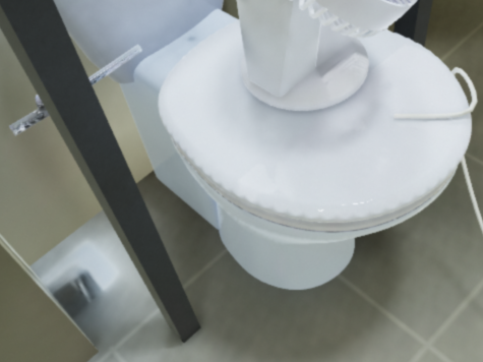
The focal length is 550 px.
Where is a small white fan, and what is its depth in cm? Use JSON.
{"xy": [298, 42], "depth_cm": 65.0}
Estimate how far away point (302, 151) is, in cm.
68.8
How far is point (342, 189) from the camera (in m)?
0.645
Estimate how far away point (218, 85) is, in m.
0.779
